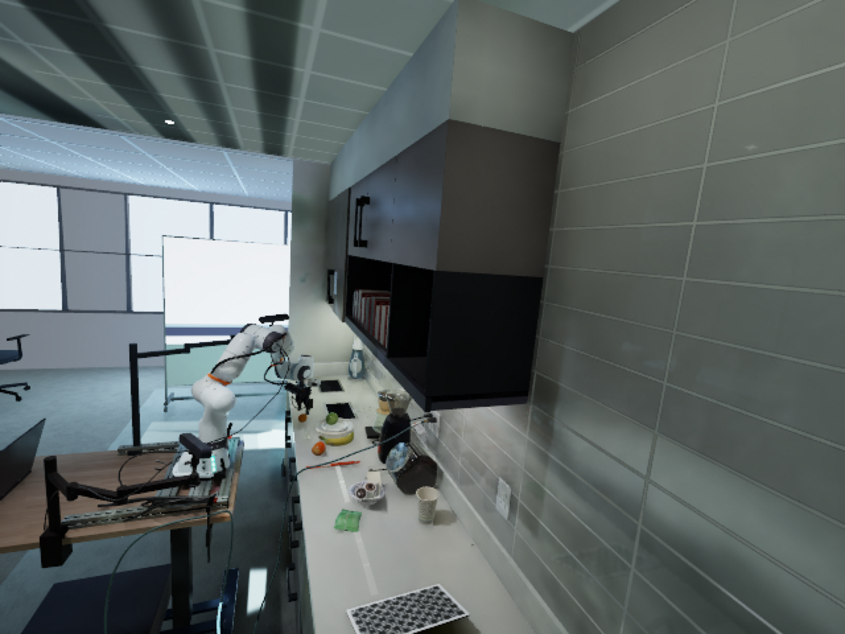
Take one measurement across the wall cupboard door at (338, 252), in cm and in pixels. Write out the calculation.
Physical size ~ 75.6 cm
Edge pixels: (336, 315), (341, 192)
Apparent size = sqrt((341 - 336)**2 + (315 - 192)**2) = 123 px
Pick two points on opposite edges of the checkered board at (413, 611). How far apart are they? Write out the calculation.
Physical size ~ 29.7 cm
Edge pixels: (353, 629), (455, 600)
Apparent size = sqrt((455 - 353)**2 + (629 - 600)**2) = 106 px
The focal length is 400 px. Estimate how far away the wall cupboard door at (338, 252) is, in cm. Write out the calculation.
Distance from the camera = focal length * physical size / apparent size = 400 * 75.6 / 123 = 245.9 cm
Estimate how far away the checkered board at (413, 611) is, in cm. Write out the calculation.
Distance from the camera = focal length * physical size / apparent size = 400 * 29.7 / 106 = 112.1 cm
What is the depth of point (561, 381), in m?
1.07
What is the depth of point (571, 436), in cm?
103.0
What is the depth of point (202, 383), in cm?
172.7
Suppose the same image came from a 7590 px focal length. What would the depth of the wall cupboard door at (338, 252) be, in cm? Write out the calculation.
Distance from the camera = focal length * physical size / apparent size = 7590 * 75.6 / 123 = 4665.1 cm
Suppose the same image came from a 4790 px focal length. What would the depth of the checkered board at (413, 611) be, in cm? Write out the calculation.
Distance from the camera = focal length * physical size / apparent size = 4790 * 29.7 / 106 = 1342.1 cm
